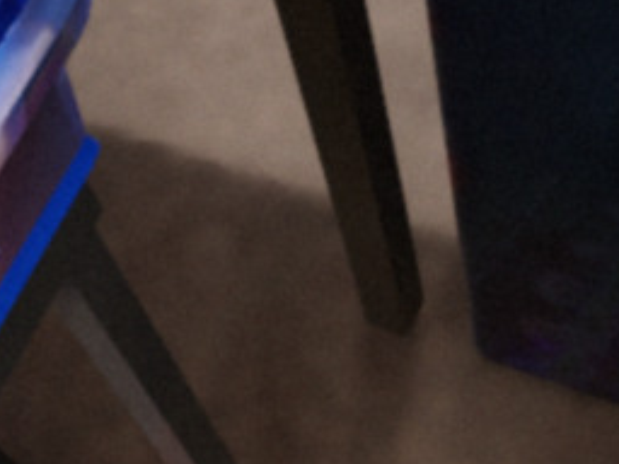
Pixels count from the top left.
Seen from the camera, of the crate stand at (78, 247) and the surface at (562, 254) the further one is the surface at (562, 254).
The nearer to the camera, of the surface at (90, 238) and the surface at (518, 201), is the surface at (90, 238).
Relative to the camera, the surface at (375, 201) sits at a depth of 1039mm.
